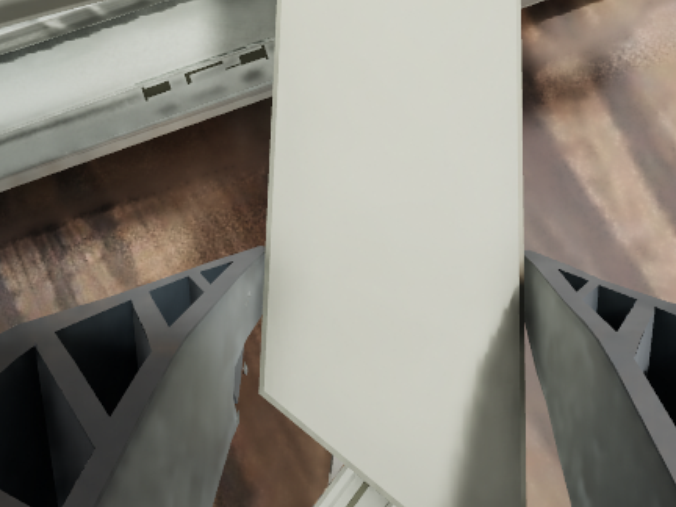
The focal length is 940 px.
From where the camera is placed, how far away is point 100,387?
9.3cm

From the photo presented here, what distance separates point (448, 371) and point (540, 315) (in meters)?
0.013

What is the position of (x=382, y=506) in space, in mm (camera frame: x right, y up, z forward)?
(5, -29, 115)

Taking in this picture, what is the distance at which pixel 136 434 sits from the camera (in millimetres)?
71

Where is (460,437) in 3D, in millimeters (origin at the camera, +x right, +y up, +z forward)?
(14, -21, 112)

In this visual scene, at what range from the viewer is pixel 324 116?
117 millimetres

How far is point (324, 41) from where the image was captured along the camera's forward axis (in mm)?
118

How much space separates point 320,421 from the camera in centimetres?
11.3

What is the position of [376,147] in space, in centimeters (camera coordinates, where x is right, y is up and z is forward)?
(0.5, 1.3, 11.6)

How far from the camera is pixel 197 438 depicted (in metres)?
0.089

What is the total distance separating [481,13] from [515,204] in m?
0.025

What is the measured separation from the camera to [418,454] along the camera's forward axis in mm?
112

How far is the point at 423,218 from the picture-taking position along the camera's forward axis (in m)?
0.115

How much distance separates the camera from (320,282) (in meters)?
0.115
